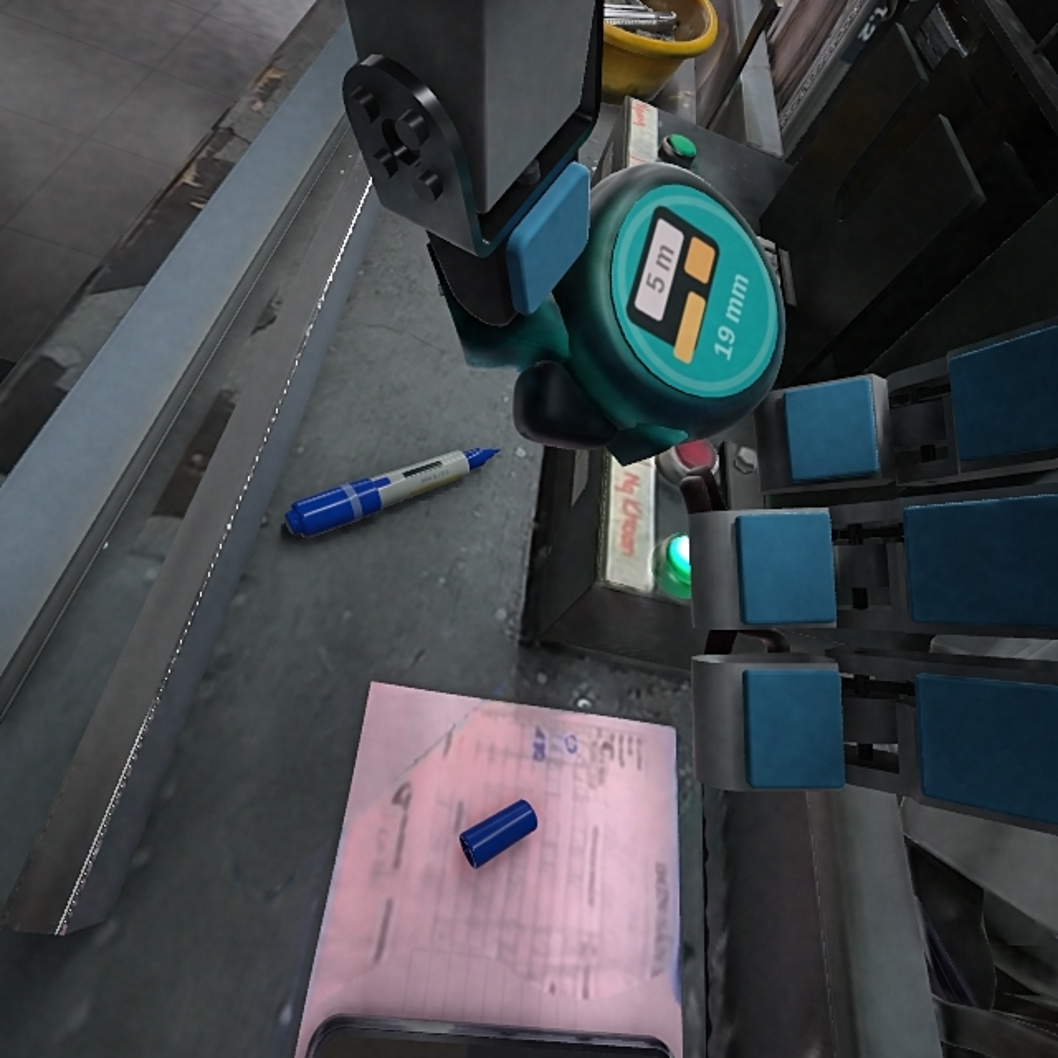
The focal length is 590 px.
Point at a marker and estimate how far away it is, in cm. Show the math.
Pixel: (369, 493)
Edge pixels: (286, 525), (500, 449)
Size in the image = √((500 - 286)² + (525 - 449)²) = 227 px
Physical size ≈ 13.3 cm
Distance = focal length · physical size / size in the image = 590 · 13.3 / 227 = 34.6 cm
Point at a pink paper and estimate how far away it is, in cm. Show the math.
Pixel: (609, 837)
Edge pixels: (333, 869), (679, 869)
Size in the image = 679 - 333 = 346 px
Physical size ≈ 16.3 cm
Distance = focal length · physical size / size in the image = 590 · 16.3 / 346 = 27.8 cm
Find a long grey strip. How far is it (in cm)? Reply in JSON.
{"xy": [63, 500], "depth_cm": 26.9}
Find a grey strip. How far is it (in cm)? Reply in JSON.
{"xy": [217, 531], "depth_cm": 25.4}
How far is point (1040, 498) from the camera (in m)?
0.099
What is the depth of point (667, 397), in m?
0.124
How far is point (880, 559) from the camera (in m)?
0.123
